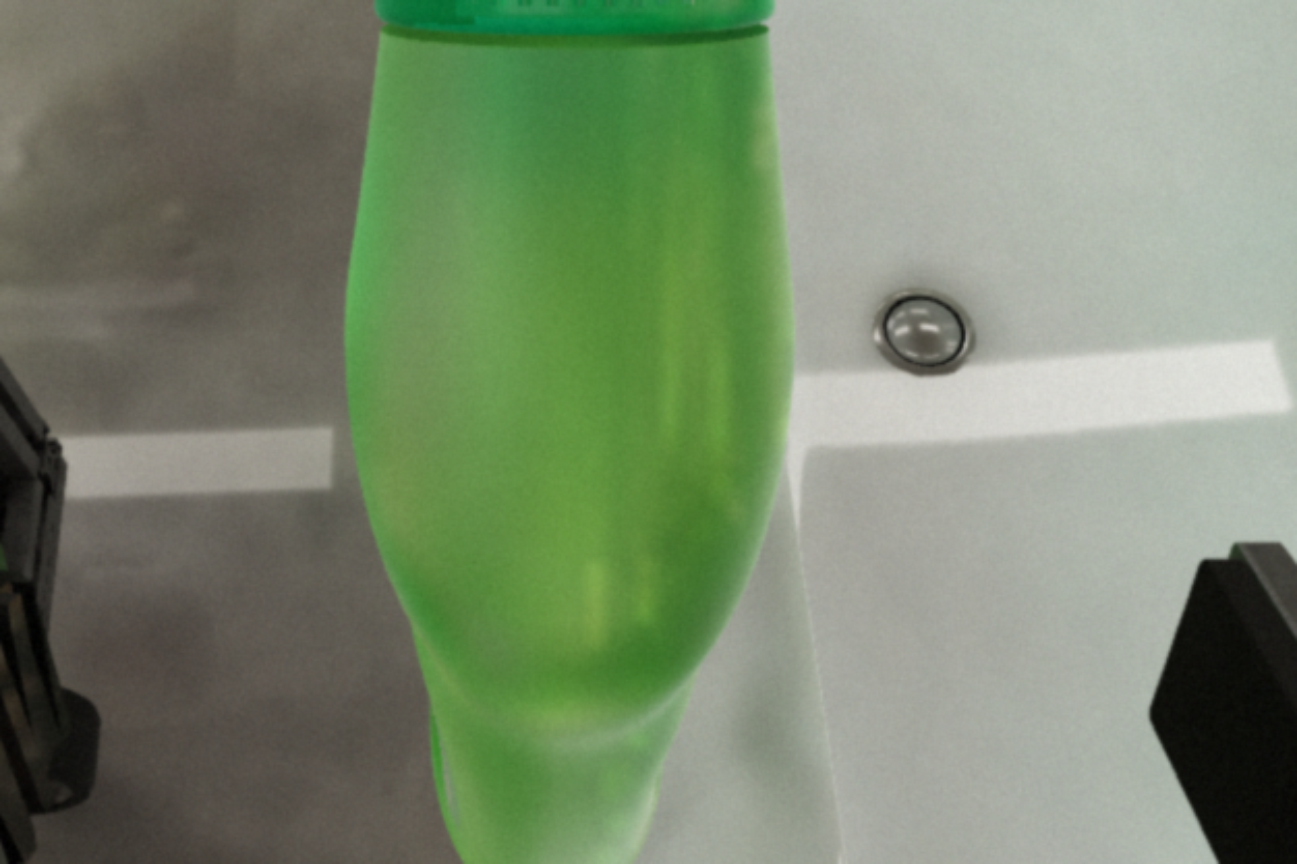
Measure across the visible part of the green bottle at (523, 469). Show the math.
Actual size ≈ 3.6 cm
Edges: (358, 470), (780, 468)
Apparent size = √((780 - 358)² + (470 - 468)²) = 422 px
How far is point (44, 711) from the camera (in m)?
0.121
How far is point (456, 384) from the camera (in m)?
0.107
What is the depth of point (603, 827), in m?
0.174
